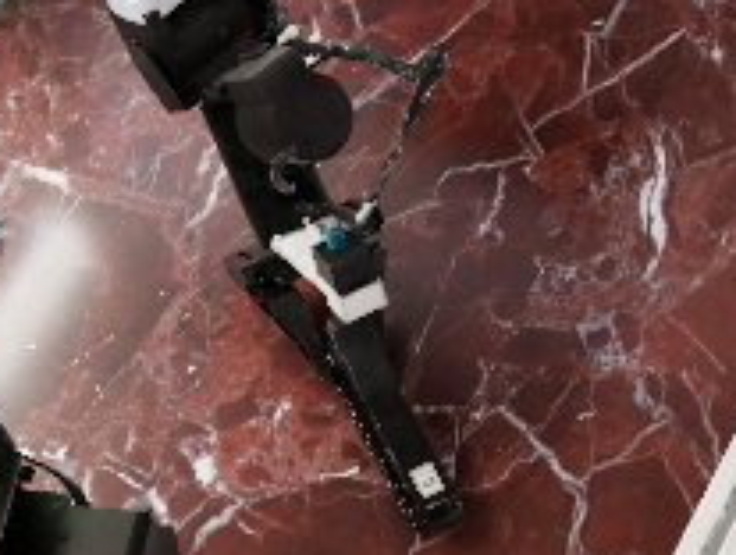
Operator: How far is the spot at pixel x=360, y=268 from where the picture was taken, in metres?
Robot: 1.65
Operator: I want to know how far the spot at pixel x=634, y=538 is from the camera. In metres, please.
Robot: 1.71
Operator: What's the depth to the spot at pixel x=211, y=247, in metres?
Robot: 1.85
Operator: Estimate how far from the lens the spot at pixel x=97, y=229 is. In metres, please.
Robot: 1.86
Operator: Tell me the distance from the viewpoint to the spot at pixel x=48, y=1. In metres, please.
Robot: 1.97
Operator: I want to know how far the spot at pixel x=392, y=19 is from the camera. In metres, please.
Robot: 1.94
